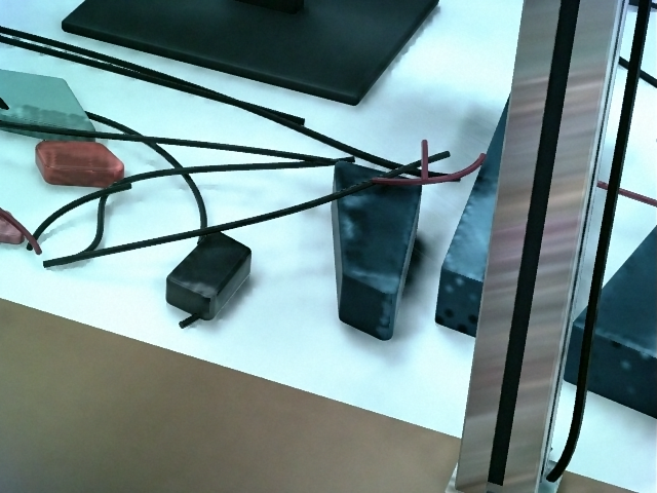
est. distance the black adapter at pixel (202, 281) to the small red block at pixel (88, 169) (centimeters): 14
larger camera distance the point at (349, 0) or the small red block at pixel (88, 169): point at (349, 0)
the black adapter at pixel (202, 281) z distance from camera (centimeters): 111
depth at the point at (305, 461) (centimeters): 101
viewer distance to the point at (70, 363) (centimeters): 106
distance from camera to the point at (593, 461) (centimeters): 103
